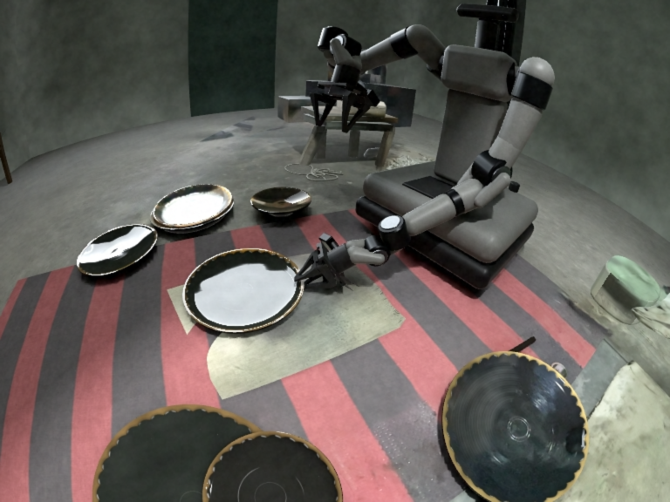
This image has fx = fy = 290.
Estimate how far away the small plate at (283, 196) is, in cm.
102.7
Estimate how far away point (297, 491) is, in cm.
30.6
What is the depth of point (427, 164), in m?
1.015
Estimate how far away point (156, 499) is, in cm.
27.0
